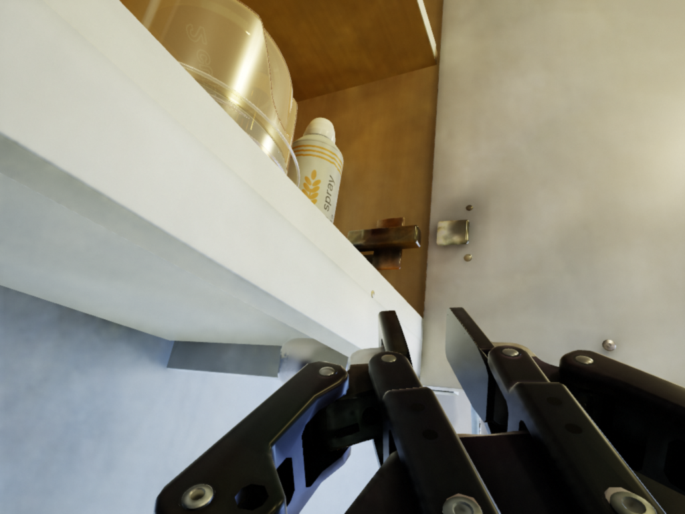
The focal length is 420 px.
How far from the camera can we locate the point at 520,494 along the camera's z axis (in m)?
0.07

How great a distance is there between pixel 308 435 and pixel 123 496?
40.9 centimetres

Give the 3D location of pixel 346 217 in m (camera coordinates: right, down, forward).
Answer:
(0.004, -0.039, 0.415)

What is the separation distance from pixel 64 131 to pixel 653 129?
1.266 ft

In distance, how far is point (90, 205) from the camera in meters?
0.11

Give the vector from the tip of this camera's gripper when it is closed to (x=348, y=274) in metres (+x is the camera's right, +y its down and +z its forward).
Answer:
(-0.028, -0.021, 0.048)

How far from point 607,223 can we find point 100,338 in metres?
0.46

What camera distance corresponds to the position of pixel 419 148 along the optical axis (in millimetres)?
411

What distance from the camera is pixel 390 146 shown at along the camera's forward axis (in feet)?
1.41

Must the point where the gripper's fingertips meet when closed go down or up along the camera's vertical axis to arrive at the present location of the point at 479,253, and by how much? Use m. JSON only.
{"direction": "up", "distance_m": 0.033}

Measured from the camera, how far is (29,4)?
88mm

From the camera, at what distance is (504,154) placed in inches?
14.20

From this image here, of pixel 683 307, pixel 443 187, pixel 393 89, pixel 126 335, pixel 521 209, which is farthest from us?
pixel 393 89

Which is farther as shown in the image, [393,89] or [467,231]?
[393,89]

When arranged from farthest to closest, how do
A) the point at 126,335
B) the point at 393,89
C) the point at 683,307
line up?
the point at 393,89 → the point at 126,335 → the point at 683,307

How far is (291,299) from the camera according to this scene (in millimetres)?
168

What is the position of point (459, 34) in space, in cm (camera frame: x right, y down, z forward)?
(12.5, -23.7, 44.3)

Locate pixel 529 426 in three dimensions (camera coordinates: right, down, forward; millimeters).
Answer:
(40, 37, 90)

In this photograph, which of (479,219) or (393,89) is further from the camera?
(393,89)

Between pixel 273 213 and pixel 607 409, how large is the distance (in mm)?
126

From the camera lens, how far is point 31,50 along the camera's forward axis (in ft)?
0.29

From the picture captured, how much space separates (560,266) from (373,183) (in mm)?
190

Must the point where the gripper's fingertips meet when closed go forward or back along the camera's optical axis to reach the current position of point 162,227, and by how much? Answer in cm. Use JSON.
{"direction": "back", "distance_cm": 5.3}

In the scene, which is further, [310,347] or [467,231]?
[467,231]

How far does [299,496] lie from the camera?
101mm

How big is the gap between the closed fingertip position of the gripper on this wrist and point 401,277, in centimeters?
19.5

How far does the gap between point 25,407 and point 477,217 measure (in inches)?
16.08
